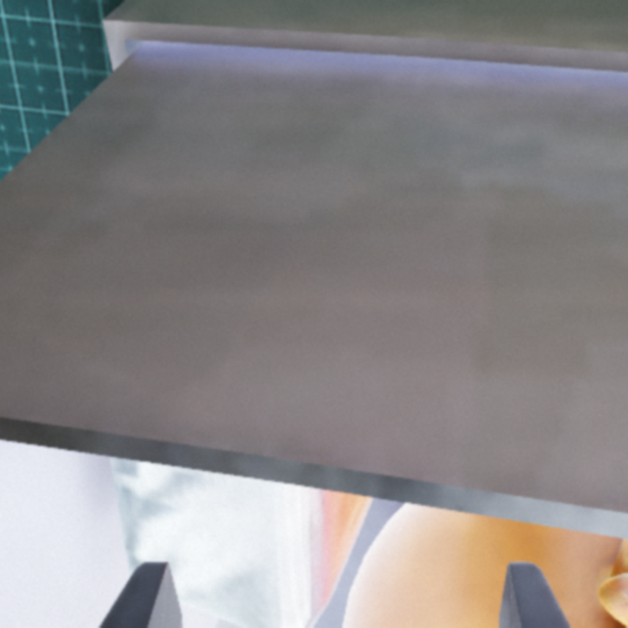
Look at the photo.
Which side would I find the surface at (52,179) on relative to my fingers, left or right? Left, I think.
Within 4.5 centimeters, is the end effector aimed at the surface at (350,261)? yes
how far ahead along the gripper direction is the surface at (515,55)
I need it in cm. Close to 6.3 centimeters.
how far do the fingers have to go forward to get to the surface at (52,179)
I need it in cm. I'd say 3.7 centimeters.
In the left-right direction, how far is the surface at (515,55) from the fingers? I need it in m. 0.023 meters right, roughly.
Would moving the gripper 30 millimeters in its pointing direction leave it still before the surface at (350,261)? no
